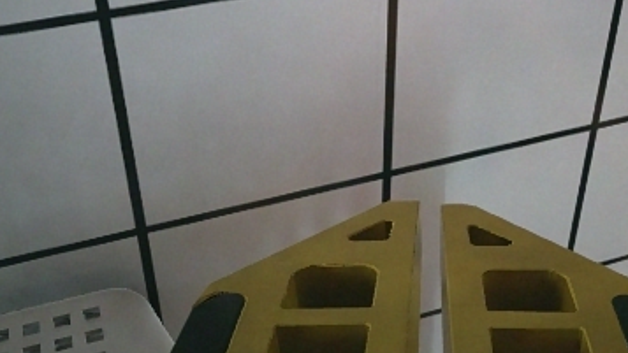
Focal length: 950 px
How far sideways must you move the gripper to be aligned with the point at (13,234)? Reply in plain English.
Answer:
Compared with the fingertips, the point at (13,234) sits off to the side by 15.3 cm left.
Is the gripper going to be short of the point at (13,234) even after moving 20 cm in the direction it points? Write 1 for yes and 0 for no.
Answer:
0
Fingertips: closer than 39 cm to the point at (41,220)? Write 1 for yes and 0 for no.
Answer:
1
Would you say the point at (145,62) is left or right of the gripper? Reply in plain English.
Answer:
To bring the tool in line with the point at (145,62), nudge it left.
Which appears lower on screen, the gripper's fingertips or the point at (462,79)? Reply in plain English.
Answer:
The gripper's fingertips are lower in the image.
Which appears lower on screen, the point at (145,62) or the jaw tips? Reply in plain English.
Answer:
The jaw tips are lower in the picture.
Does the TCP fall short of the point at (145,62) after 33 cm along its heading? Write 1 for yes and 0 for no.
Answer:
0
